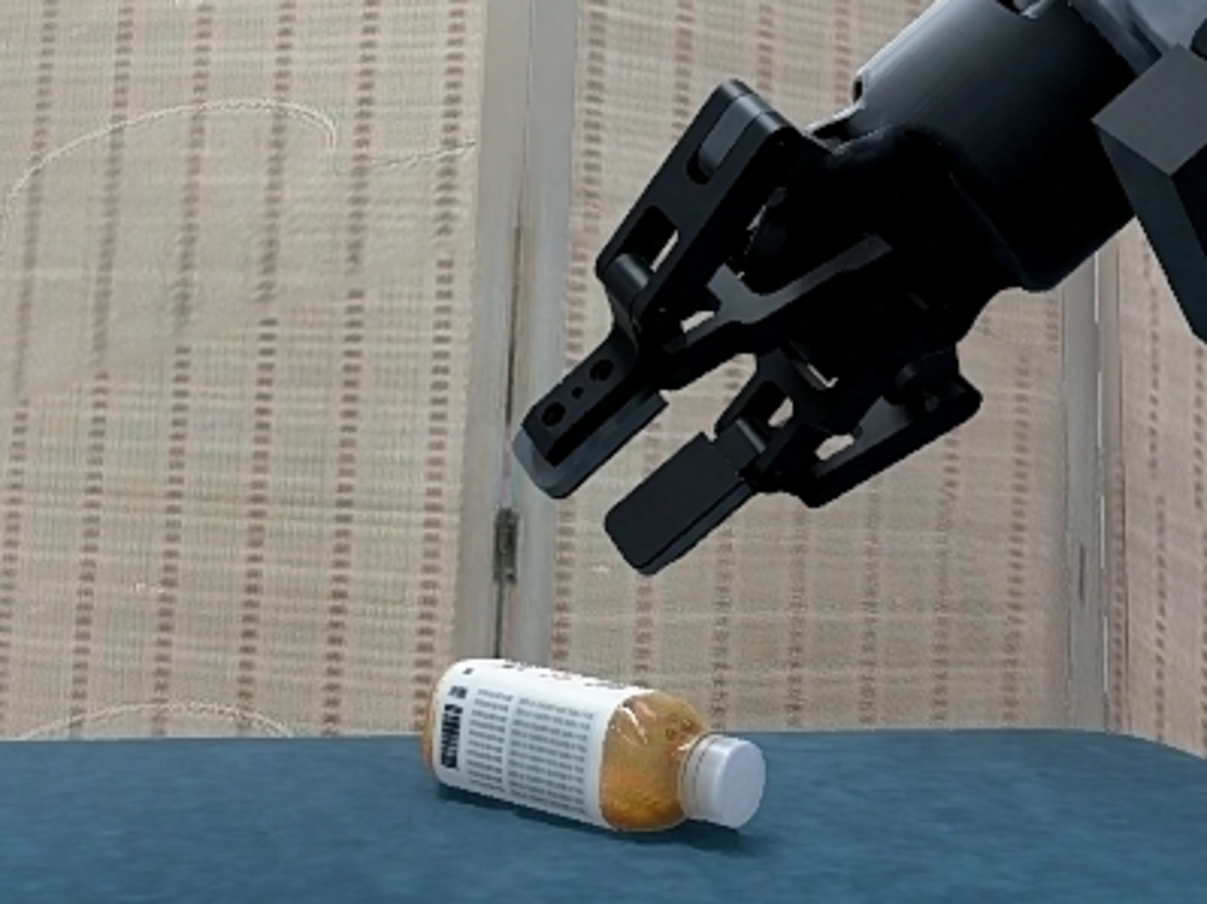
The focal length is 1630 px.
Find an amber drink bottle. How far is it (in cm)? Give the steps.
Location: (527, 745)
Opposite edges: (544, 809), (577, 674)
Apparent span = √((577 - 544)² + (809 - 674)²) = 139 px
Real span ≈ 6.4 cm
Distance from the camera = focal length × real span / apparent span = 1630 × 6.4 / 139 = 75.1 cm
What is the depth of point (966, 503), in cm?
123.7
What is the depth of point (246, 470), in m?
1.108
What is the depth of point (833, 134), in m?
0.398
